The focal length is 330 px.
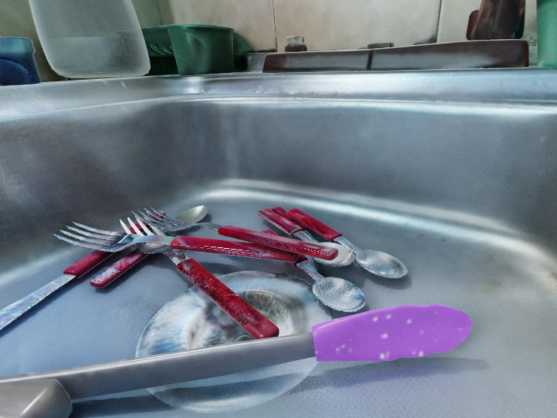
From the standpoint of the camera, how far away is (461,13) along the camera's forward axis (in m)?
0.31

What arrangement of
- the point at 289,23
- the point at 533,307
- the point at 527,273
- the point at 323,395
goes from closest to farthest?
the point at 323,395, the point at 533,307, the point at 527,273, the point at 289,23

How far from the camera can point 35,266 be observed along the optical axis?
0.895ft

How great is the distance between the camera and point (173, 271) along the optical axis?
0.842ft

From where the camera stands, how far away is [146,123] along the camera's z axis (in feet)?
1.15

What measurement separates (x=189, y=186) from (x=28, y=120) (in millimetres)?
140

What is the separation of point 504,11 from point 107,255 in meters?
0.36

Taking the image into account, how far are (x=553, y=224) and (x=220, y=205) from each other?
297mm

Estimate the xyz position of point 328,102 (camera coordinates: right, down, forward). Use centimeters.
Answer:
(4.9, -9.7, 30.6)

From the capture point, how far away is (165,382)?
0.489 ft

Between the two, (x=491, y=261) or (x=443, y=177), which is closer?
(x=491, y=261)

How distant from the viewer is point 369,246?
0.842ft

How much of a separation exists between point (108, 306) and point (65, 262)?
8.0cm

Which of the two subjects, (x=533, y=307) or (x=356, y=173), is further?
(x=356, y=173)

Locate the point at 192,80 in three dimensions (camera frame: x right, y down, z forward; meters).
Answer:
(-0.097, -0.149, 0.415)

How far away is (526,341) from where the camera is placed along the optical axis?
0.15 meters

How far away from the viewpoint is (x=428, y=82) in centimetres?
26.5

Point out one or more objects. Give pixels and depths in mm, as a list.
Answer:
- red handled fork (225, 295): 199 mm
- dinner knife (3, 319): 213 mm
- red-handled utensil (99, 280): 238 mm
- translucent container (77, 1): 356 mm
